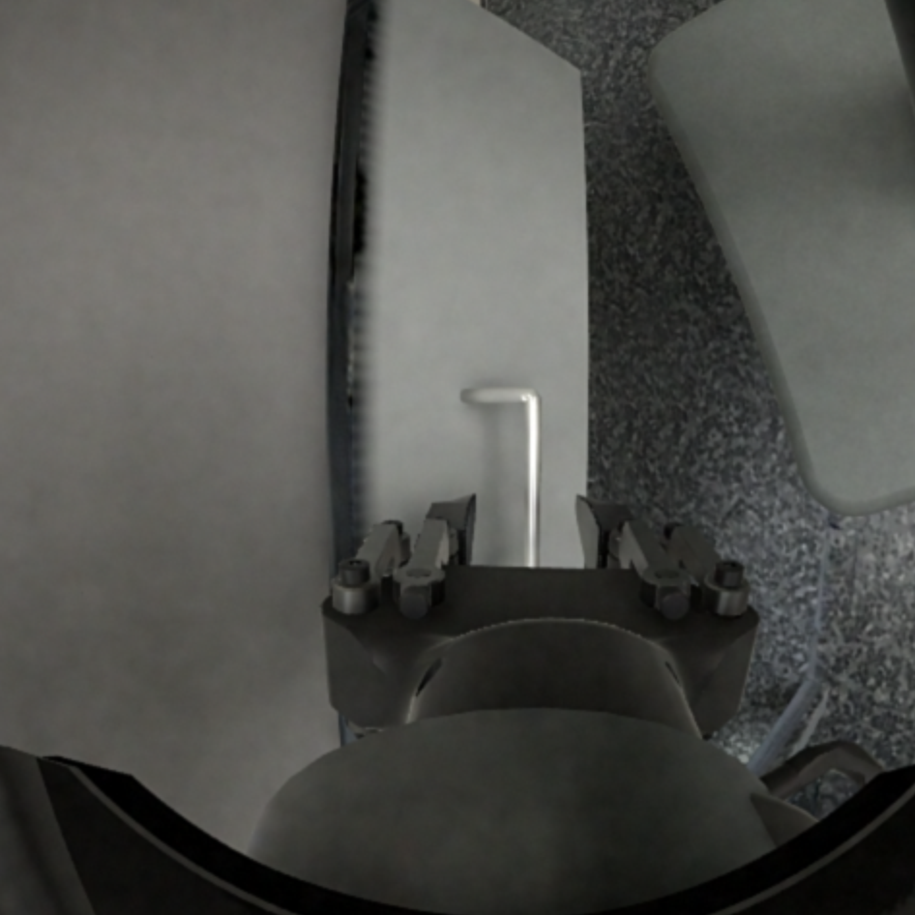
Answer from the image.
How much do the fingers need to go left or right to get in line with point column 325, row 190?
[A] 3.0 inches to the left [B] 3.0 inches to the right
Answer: A
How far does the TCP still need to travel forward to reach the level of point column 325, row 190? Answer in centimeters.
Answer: 0.5 centimeters
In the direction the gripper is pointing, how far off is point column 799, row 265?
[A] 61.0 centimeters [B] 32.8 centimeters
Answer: B
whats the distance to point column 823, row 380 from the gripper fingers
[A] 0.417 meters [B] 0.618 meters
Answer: A
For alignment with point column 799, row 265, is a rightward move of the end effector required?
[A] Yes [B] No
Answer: A
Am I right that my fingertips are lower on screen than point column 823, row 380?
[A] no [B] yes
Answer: B
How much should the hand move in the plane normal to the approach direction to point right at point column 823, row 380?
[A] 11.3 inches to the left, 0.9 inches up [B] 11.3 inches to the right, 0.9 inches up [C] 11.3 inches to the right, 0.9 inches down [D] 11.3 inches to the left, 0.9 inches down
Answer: B
